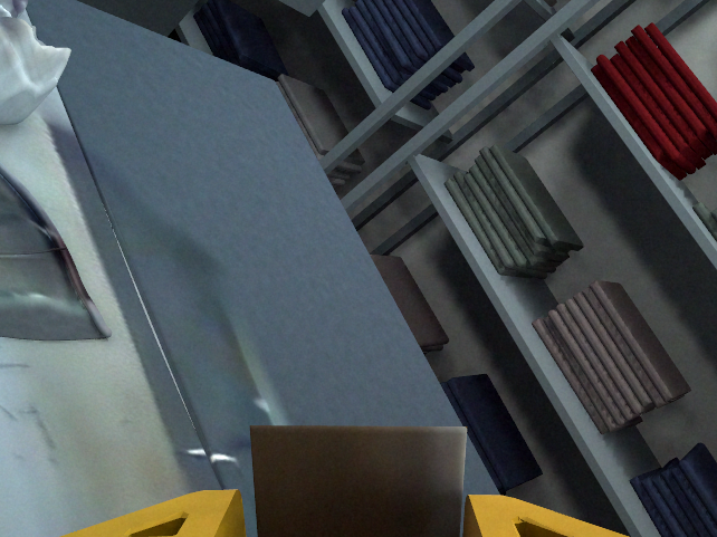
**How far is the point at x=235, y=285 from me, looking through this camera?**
873 millimetres

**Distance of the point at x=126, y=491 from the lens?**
596 millimetres

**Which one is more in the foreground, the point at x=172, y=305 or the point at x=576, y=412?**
The point at x=172, y=305

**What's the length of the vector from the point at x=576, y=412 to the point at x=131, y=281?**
1447 millimetres

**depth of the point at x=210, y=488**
660 millimetres

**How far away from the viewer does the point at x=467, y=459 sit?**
1030 millimetres

